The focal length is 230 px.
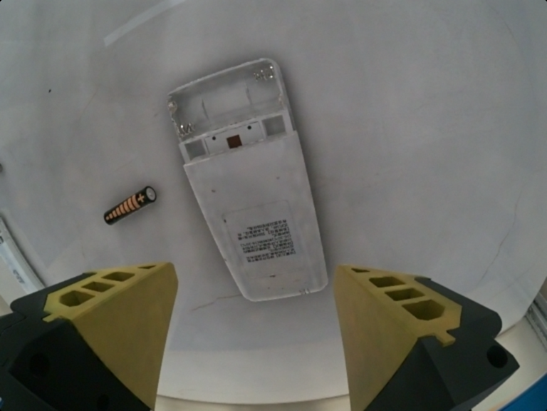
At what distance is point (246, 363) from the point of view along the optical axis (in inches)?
8.57

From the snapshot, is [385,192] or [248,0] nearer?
[248,0]

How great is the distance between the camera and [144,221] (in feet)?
0.44

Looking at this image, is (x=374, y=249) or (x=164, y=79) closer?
(x=164, y=79)

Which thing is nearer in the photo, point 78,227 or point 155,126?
point 155,126

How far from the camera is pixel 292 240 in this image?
11.4cm

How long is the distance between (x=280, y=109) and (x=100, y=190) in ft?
0.41

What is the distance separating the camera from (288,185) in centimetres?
10.1

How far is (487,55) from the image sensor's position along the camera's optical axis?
3.07 inches

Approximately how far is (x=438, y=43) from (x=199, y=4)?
123mm

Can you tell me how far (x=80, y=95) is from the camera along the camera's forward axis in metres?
0.10

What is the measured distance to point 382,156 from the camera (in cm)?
11.3

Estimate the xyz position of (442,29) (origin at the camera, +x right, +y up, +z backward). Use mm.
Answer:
(91, 94, -77)

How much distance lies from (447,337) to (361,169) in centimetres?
9.7

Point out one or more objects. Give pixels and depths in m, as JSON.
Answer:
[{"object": "white remote control", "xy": [226, 110], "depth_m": 0.099}]

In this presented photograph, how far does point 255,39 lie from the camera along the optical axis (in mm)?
89

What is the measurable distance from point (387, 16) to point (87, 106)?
17.2cm

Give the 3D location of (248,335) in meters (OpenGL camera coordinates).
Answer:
(-0.022, -0.117, -0.188)
